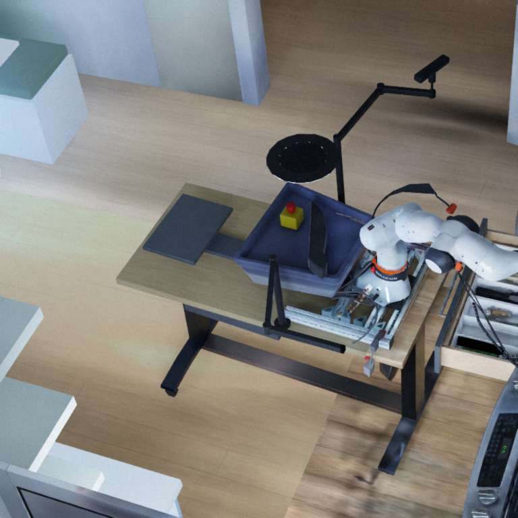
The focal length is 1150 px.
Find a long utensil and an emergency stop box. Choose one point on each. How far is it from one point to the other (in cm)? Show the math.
Long utensil: pixel (502, 296), depth: about 428.7 cm
Emergency stop box: pixel (288, 218), depth: about 440.1 cm
Gap across the image: about 85.0 cm
Depth gap = 440.1 - 428.7 = 11.4 cm
Distance = sqrt(gap across the image^2 + depth gap^2) = sqrt(85.0^2 + 11.4^2) = 85.8 cm
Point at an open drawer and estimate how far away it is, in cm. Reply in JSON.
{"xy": [457, 358], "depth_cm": 411.0}
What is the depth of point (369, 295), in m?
4.312
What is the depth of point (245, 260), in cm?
430.3
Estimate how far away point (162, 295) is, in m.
4.517
